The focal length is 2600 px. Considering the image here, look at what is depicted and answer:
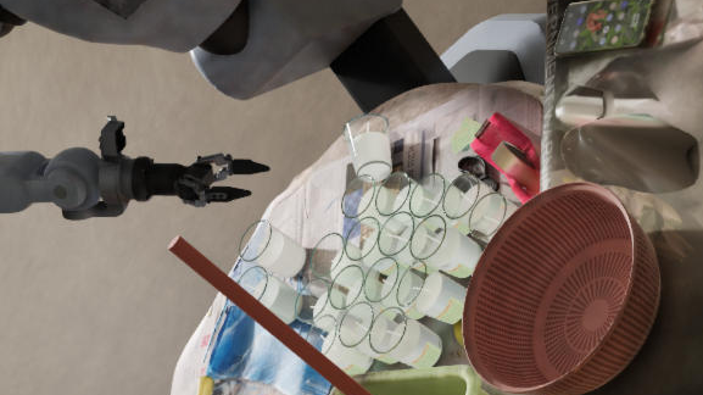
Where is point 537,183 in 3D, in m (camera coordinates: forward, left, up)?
(3.494, -0.251, 0.019)

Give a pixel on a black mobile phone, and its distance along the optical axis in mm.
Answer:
(629, 18), 3318 mm

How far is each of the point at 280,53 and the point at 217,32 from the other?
0.350 ft

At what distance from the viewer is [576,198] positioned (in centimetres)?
315.0

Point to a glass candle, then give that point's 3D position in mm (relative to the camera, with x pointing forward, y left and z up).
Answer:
(266,241), at (3944, 129, -67)

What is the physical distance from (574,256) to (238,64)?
100.0 cm

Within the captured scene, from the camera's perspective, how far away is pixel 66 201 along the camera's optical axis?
3.92m

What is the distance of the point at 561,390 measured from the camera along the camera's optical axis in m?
3.04

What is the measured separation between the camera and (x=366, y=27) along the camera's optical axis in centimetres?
433.4

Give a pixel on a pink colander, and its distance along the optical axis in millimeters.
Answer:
[564, 294], 3197 millimeters

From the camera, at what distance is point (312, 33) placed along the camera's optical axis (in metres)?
4.06

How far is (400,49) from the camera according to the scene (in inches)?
171.03

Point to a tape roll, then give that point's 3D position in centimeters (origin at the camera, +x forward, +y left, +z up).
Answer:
(517,161), at (349.0, -22.2, 4.8)

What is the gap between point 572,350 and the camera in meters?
3.15

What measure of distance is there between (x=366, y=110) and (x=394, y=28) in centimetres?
14.5

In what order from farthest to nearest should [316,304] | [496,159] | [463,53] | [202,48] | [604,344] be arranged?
[463,53] → [202,48] → [316,304] → [496,159] → [604,344]

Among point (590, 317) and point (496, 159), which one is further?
point (496, 159)

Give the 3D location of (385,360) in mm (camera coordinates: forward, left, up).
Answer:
(3671, -48, -230)

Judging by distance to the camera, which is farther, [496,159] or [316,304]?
[316,304]

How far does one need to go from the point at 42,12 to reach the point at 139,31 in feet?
0.51

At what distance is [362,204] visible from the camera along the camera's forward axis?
3.80 meters
